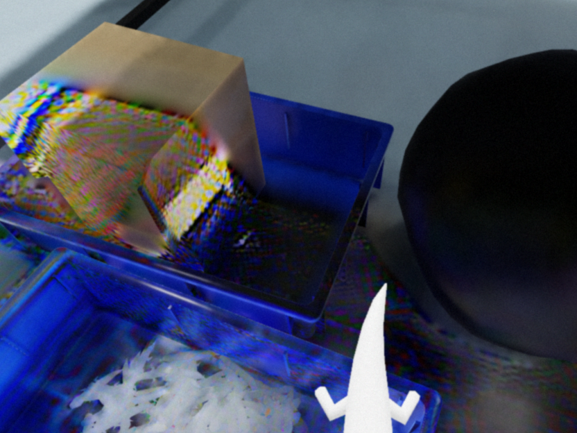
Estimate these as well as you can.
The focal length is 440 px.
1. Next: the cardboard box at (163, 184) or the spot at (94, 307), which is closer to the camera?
cardboard box at (163, 184)
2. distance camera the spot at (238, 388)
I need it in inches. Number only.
26
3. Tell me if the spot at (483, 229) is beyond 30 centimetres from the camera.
Yes.
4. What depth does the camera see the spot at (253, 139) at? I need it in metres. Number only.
0.84
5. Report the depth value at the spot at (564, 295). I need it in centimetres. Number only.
50
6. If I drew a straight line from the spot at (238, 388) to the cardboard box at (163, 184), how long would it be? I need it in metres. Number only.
0.32
